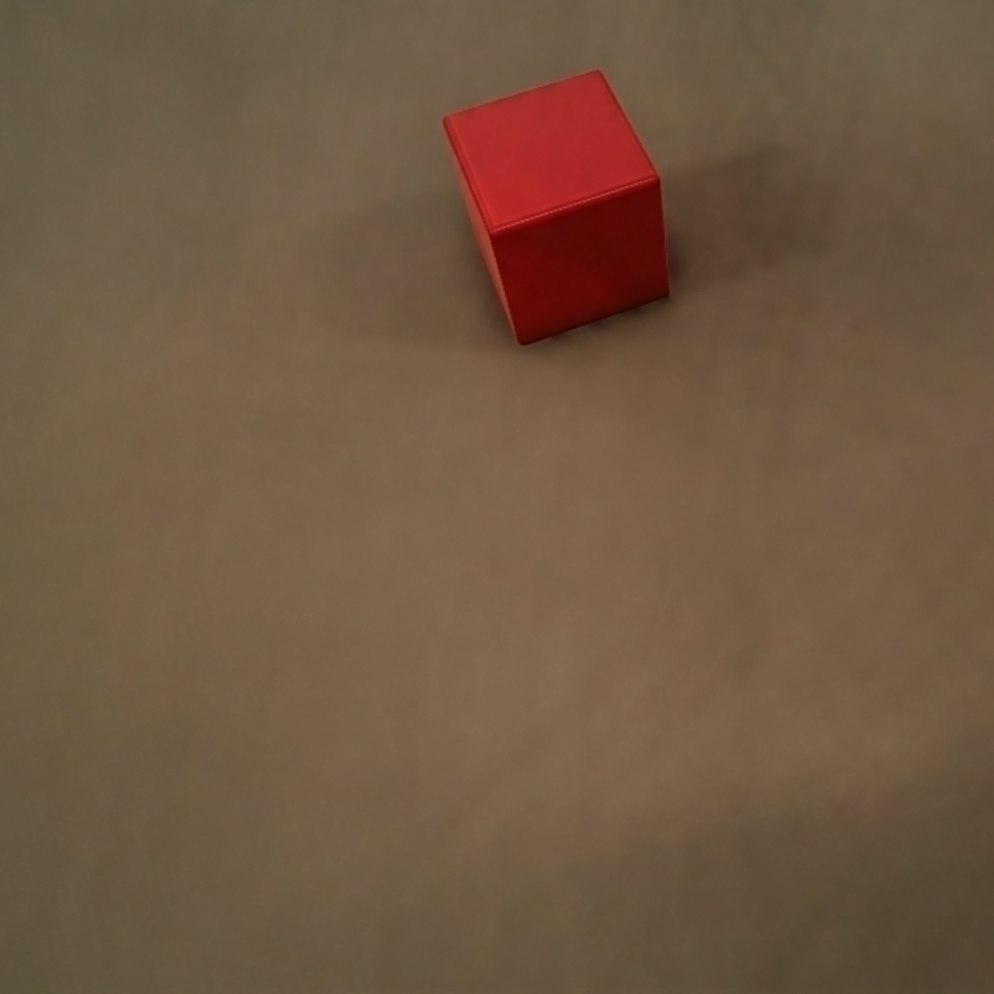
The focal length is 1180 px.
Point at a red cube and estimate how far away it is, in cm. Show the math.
Location: (603, 208)
Edge pixels: (528, 90), (604, 318)
Size in the image = √((604 − 528)² + (318 − 90)²) = 240 px
True size ≈ 6.8 cm
Distance from the camera = focal length × true size / size in the image = 1180 × 6.8 / 240 = 33.4 cm
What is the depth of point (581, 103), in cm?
33.7
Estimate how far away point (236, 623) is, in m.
0.31
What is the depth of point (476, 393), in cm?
34.7
